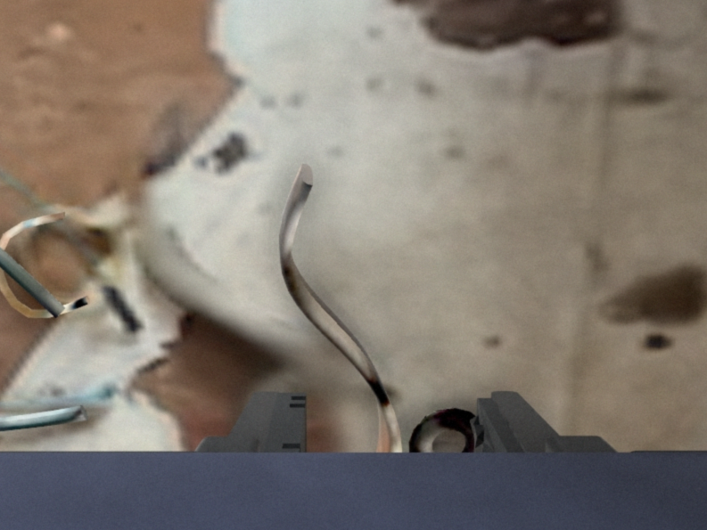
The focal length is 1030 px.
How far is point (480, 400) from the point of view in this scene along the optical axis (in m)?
0.141

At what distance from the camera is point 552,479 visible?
60mm

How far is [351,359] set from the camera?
0.162m

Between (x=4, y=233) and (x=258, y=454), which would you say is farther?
(x=4, y=233)

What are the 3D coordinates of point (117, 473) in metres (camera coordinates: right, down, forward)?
(-0.014, 0.012, 0.060)

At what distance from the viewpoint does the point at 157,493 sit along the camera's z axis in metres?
0.057

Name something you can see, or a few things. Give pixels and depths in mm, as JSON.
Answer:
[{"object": "thin wavy strip", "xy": [329, 328], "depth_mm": 160}]

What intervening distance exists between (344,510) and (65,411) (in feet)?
0.439

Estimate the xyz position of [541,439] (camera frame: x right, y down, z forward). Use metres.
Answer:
(0.022, 0.021, 0.121)

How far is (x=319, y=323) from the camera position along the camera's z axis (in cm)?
15.9

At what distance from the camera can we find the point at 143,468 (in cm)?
6.1

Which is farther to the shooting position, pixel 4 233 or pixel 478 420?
pixel 4 233

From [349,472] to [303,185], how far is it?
0.092 meters

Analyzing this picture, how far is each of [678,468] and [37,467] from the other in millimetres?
38

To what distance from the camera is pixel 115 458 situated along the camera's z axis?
63 mm

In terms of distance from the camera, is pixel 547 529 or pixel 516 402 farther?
pixel 516 402

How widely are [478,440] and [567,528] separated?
0.085 m

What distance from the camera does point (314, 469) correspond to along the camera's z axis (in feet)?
0.200
